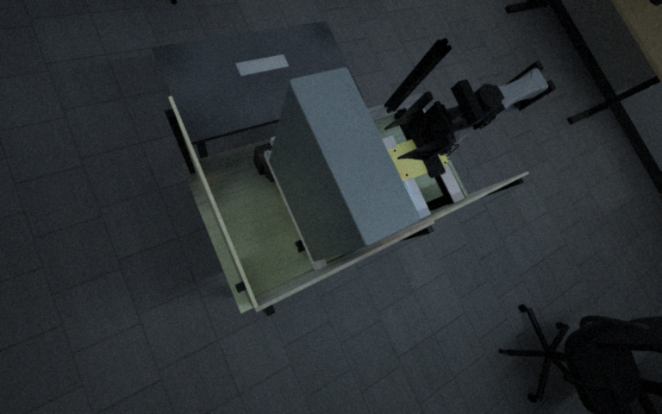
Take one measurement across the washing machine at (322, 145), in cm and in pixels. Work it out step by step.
Physical size ≈ 37.4 cm
Opposite edges: (292, 79), (369, 245)
Size in the image = √((369 - 292)² + (245 - 79)²) = 183 px
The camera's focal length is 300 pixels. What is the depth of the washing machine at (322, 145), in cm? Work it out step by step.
Depth = focal length · physical size / size in the image = 300 · 37.4 / 183 = 61.3 cm
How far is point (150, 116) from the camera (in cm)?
183.3
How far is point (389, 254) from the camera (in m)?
2.08
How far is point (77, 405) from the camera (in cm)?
142.3
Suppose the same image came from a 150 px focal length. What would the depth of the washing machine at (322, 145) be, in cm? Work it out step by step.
Depth = focal length · physical size / size in the image = 150 · 37.4 / 183 = 30.7 cm
